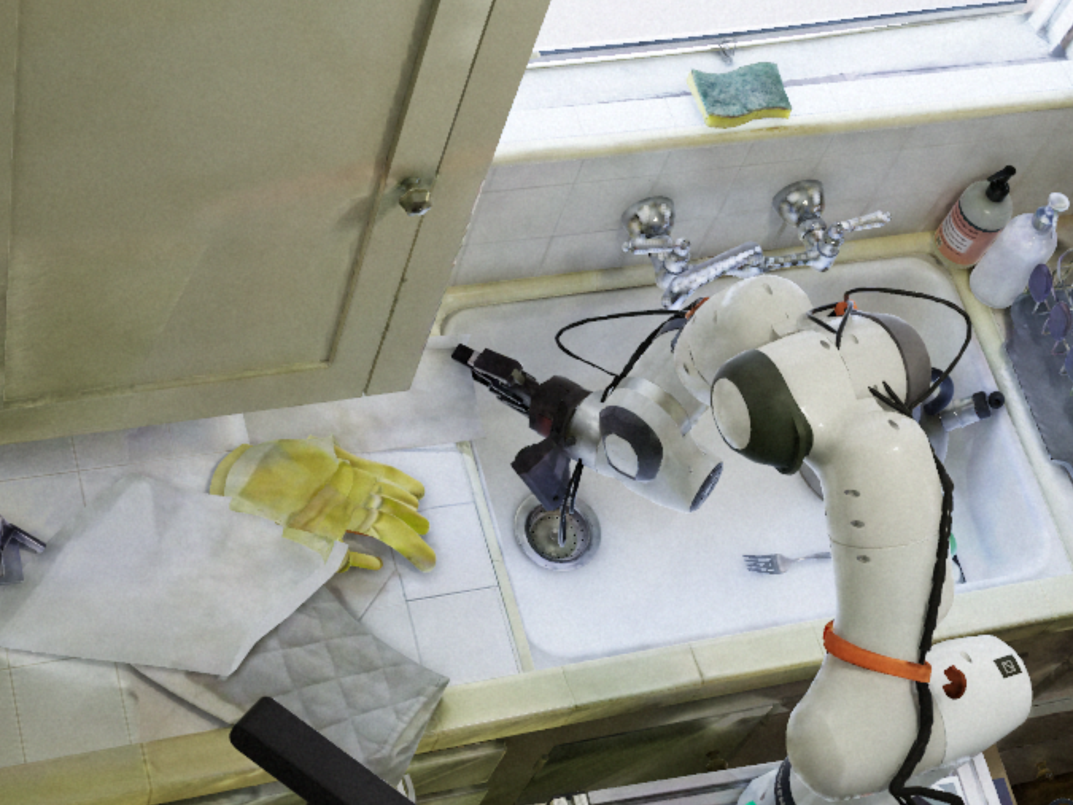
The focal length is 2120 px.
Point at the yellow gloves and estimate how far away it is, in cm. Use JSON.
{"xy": [302, 505], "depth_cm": 236.0}
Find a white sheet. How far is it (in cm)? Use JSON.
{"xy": [164, 610], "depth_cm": 228.8}
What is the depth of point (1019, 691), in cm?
201.9
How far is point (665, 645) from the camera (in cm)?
246.5
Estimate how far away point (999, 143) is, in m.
2.678
